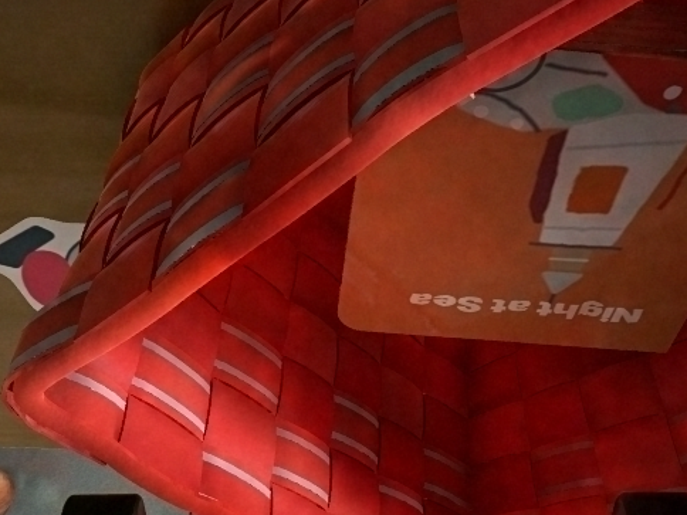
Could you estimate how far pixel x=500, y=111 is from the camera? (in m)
0.151 m
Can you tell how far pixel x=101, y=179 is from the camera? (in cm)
22.1 cm
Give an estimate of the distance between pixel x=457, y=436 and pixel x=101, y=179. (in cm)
10.7 cm
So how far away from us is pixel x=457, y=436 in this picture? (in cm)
23.2 cm
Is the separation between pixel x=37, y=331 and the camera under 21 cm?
yes
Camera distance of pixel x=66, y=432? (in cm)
14.0 cm
